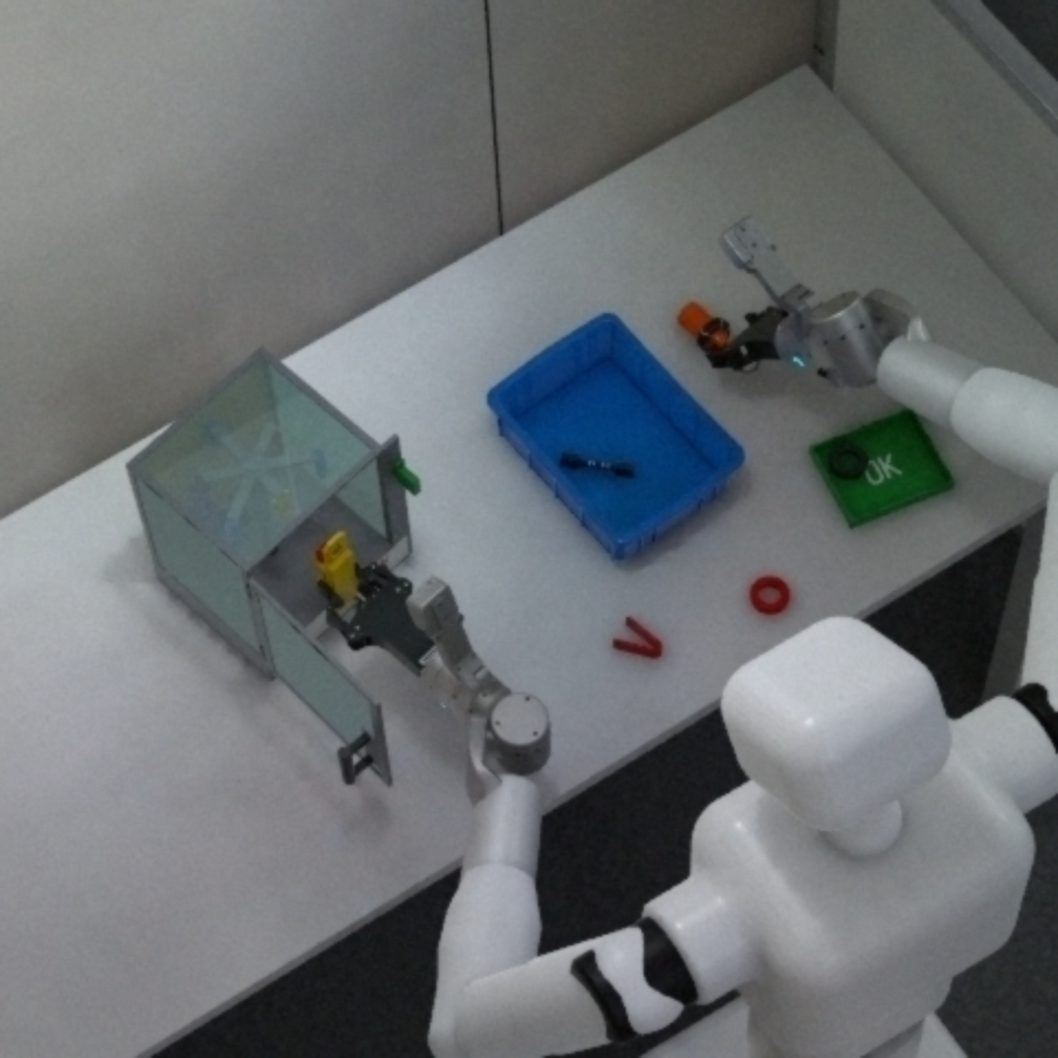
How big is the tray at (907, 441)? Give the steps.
Real size ≈ 12.8 cm
Opposite edges: (828, 488), (934, 446)
Size in the image = √((934 − 828)² + (488 − 446)²) = 114 px
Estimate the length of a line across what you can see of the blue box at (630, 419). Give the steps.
Real size ≈ 18.1 cm
Opposite edges: (551, 491), (674, 379)
Size in the image = √((674 − 551)² + (491 − 379)²) = 166 px
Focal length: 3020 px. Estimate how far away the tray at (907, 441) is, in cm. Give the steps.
Distance from the camera = focal length × real size / size in the image = 3020 × 12.8 / 114 = 339.1 cm
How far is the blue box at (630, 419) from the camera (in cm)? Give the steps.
Distance from the camera = focal length × real size / size in the image = 3020 × 18.1 / 166 = 329.3 cm
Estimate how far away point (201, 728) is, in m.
3.20
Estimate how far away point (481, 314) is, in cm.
342.5
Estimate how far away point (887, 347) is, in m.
3.01
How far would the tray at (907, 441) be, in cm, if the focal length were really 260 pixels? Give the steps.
Distance from the camera = focal length × real size / size in the image = 260 × 12.8 / 114 = 29.2 cm
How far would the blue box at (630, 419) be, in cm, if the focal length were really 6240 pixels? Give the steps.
Distance from the camera = focal length × real size / size in the image = 6240 × 18.1 / 166 = 680.4 cm
